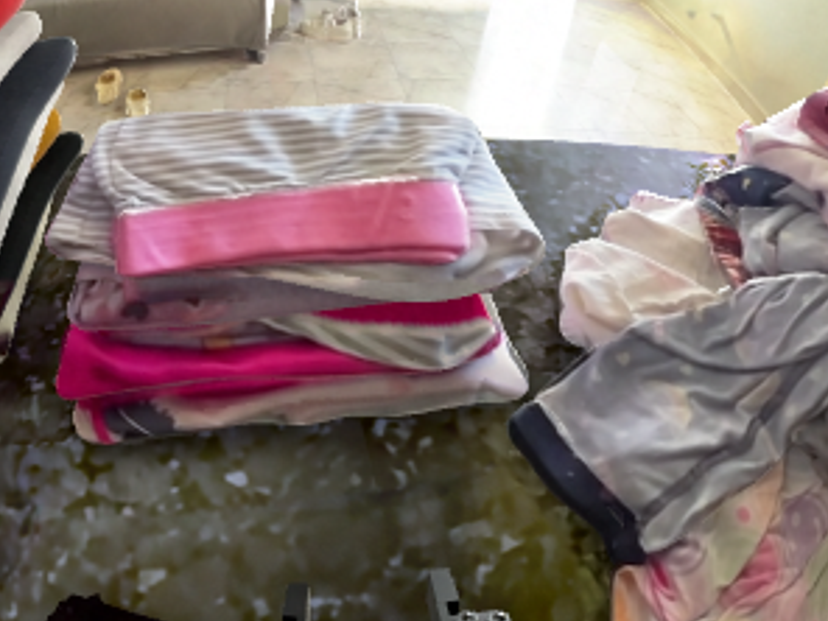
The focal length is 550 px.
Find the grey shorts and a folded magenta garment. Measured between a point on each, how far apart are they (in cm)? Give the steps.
Grey shorts: pixel (655, 468), depth ≈ 23.6 cm
Folded magenta garment: pixel (440, 339), depth ≈ 25.2 cm
Gap across the image ≈ 12.4 cm
Depth gap = 25.2 - 23.6 = 1.6 cm
Straight-line distance = sqrt(gap across the image^2 + depth gap^2) = sqrt(12.4^2 + 1.6^2) = 12.5 cm
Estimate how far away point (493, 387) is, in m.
0.268
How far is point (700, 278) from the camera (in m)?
0.300
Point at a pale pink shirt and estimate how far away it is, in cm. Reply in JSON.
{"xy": [658, 250], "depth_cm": 31.6}
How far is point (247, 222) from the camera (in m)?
0.235
